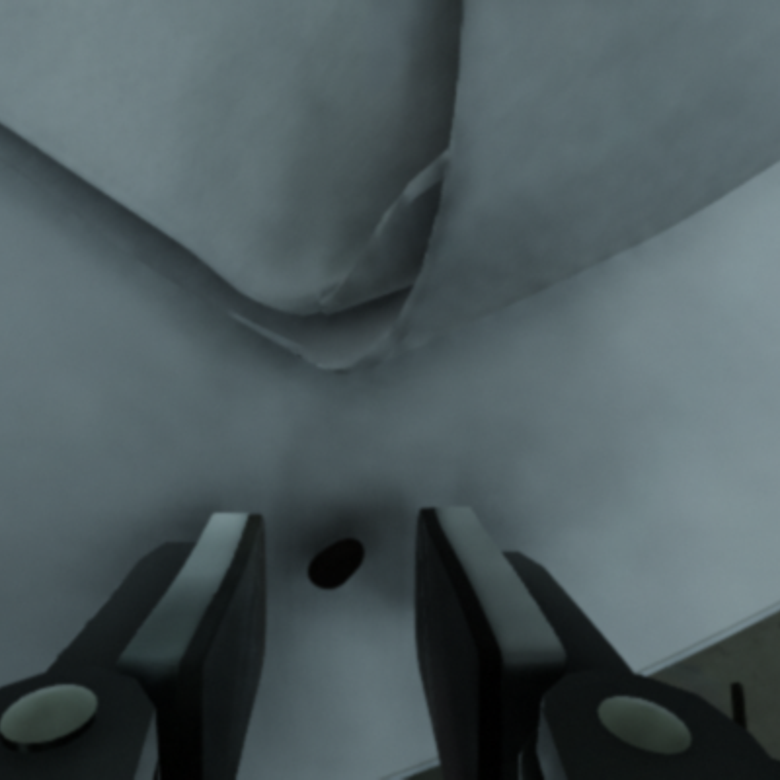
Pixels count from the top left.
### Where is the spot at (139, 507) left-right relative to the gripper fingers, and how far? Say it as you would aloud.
Left: three centimetres

